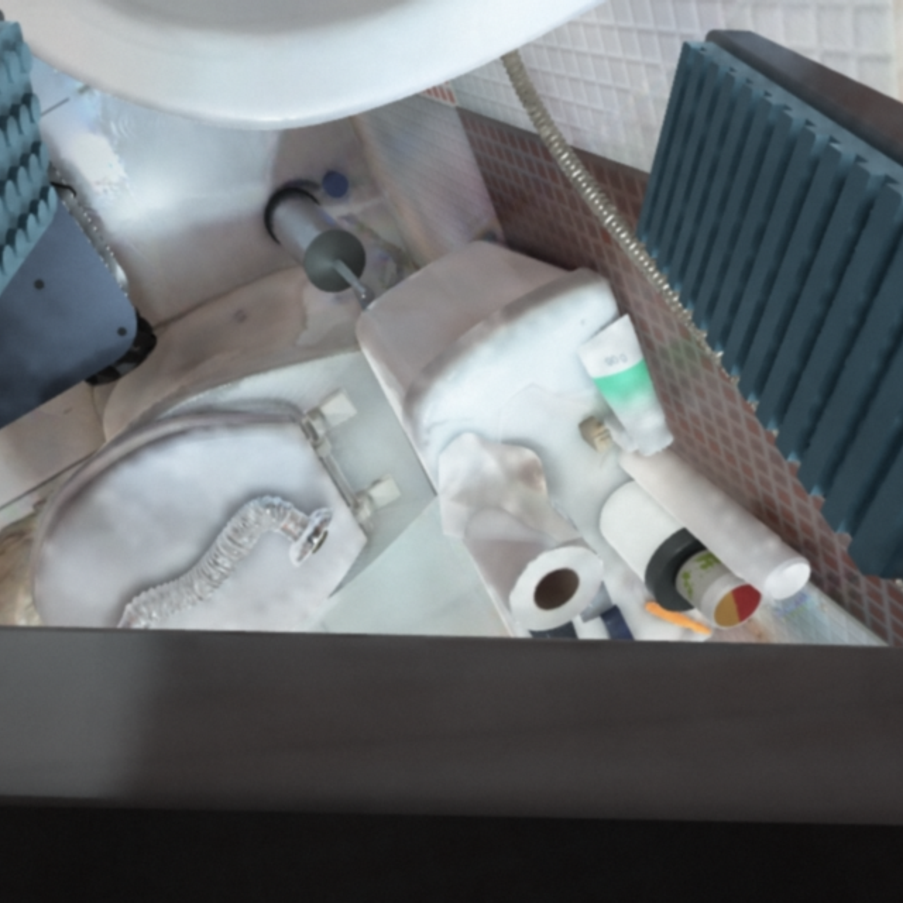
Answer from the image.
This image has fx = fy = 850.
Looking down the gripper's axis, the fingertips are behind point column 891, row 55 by 288 millimeters.
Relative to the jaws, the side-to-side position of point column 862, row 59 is 230 millimeters right.
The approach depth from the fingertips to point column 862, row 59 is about 303 millimeters.
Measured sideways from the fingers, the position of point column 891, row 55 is 233 millimeters right.
